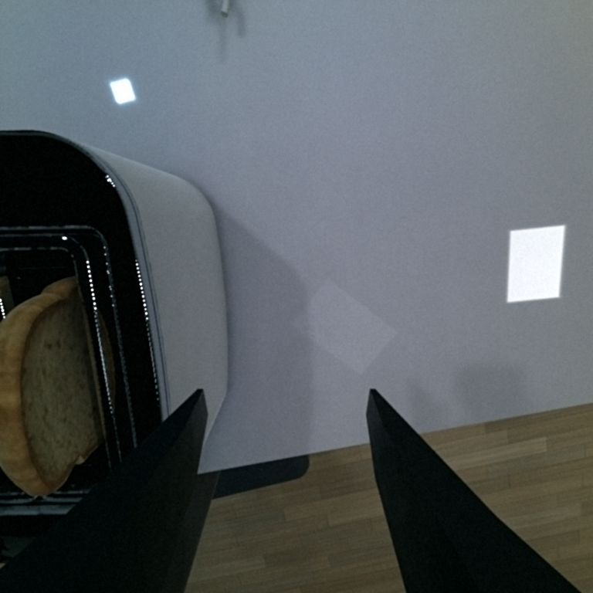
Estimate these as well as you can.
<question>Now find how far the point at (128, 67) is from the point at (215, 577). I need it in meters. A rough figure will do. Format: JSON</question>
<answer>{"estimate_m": 1.80}</answer>
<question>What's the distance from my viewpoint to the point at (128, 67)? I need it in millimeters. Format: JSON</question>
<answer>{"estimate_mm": 303}</answer>
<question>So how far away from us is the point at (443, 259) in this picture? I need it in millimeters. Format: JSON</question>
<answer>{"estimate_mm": 346}</answer>
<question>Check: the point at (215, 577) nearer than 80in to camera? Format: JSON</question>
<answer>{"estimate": true}</answer>
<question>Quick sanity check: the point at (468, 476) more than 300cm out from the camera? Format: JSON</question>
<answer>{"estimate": false}</answer>
